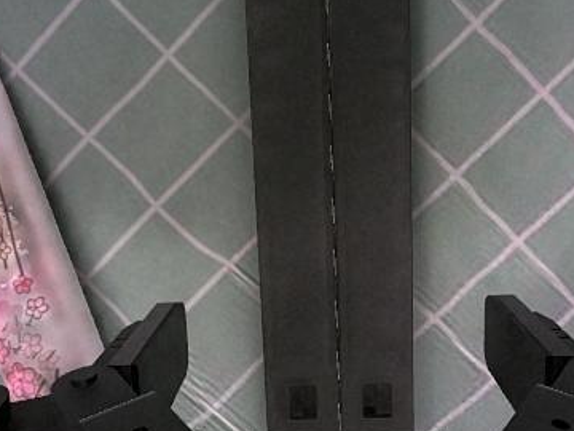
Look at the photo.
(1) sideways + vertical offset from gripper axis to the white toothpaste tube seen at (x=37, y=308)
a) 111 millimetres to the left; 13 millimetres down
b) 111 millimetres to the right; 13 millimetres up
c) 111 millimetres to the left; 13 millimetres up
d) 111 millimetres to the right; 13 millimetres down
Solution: a)
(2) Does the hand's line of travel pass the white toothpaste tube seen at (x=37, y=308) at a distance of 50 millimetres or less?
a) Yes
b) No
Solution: b)
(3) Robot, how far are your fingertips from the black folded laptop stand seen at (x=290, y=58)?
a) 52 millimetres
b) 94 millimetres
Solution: b)
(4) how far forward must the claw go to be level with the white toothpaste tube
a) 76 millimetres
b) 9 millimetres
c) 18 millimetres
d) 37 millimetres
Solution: d)
